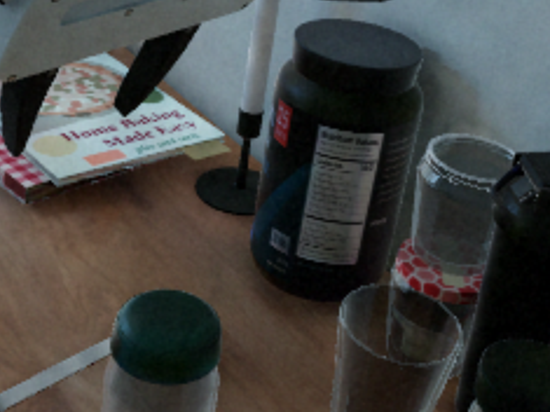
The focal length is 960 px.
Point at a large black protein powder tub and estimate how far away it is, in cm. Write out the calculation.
Position in the image: (298, 225)
Endpoints: (260, 173), (402, 197)
Span in the image = sqrt((402 - 260)^2 + (197 - 173)^2) = 144 px
Real span ≈ 12.6 cm
Distance from the camera = focal length * real span / span in the image = 960 * 12.6 / 144 = 84.0 cm
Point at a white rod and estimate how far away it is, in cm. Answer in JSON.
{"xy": [258, 90], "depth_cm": 96.5}
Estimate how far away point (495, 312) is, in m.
0.696
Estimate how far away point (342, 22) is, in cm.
86.3
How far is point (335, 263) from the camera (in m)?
0.834
